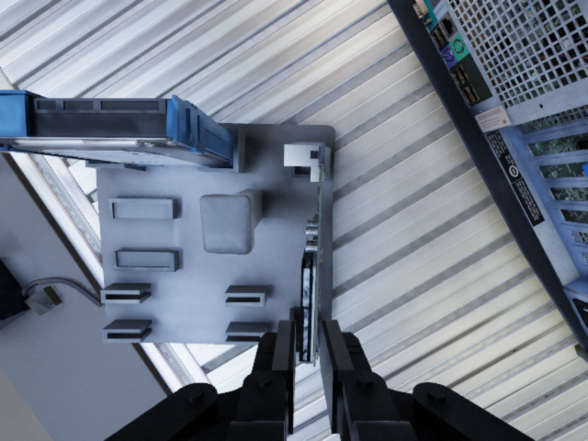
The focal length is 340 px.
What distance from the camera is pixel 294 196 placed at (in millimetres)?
311

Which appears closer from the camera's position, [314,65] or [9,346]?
[314,65]

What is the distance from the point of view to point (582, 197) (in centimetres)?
29.3

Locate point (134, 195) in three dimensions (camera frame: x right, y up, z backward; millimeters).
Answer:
(-148, 23, -312)

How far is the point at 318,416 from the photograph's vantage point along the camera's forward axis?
0.337 m

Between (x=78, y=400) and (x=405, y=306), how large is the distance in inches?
26.79

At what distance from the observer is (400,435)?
7.0cm

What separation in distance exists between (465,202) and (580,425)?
0.838ft

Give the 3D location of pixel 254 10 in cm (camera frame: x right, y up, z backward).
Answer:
(-3.5, 18.8, -30.1)

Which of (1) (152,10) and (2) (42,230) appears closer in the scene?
(1) (152,10)

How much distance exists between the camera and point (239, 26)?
302 mm

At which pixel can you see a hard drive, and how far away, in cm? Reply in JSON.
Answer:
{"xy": [61, 132], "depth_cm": 15.4}

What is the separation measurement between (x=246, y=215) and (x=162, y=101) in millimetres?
66

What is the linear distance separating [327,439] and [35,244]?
0.619 metres

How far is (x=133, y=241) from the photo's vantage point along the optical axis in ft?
1.037

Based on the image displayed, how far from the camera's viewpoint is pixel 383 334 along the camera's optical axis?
328 mm

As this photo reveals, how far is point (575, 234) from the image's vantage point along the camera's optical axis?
278mm

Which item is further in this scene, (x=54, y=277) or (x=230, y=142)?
(x=54, y=277)

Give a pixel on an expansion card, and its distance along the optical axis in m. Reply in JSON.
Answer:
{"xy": [310, 319], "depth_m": 0.241}
